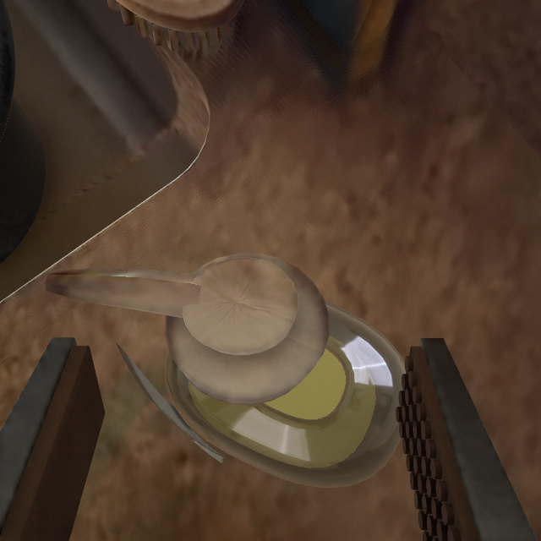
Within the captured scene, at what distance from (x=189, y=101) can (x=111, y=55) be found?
113 mm

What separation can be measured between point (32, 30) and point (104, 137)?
93 mm

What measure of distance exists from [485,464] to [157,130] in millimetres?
341

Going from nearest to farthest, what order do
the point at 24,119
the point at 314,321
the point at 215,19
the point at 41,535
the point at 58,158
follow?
the point at 41,535 → the point at 314,321 → the point at 215,19 → the point at 24,119 → the point at 58,158

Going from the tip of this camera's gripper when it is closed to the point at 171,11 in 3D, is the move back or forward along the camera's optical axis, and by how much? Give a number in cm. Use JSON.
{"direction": "forward", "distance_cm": 12.4}

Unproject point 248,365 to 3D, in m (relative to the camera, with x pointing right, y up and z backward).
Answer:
(-0.004, -0.018, -0.117)

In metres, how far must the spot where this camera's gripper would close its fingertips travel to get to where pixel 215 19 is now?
0.180

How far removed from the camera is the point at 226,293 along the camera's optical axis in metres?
0.098

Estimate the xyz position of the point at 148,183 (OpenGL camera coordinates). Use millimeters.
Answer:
(-78, 55, -388)

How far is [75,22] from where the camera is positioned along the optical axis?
41.1cm

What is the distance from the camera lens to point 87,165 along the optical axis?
0.391 m

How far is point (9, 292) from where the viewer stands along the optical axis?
0.373 meters

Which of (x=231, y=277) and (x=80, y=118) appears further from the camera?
(x=80, y=118)

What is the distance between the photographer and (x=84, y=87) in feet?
1.319

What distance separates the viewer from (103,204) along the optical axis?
386mm

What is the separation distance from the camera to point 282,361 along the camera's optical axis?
0.386 feet

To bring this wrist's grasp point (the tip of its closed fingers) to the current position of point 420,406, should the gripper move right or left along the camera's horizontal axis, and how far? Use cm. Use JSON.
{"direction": "right", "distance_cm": 3.1}

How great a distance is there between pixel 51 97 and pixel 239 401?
1.102 ft

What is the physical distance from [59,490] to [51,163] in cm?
32.6

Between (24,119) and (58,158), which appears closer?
(24,119)

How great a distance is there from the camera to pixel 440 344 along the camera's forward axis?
0.117m

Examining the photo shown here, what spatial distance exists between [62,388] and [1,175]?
24.9 centimetres

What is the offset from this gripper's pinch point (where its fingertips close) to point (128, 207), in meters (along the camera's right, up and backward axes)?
(-0.085, 0.058, -0.255)

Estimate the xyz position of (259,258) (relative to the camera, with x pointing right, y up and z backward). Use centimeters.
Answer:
(-0.2, 0.2, -12.0)

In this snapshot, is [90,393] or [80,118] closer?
[90,393]

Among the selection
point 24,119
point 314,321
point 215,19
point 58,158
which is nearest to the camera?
point 314,321

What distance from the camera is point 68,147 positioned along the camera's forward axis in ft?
1.293
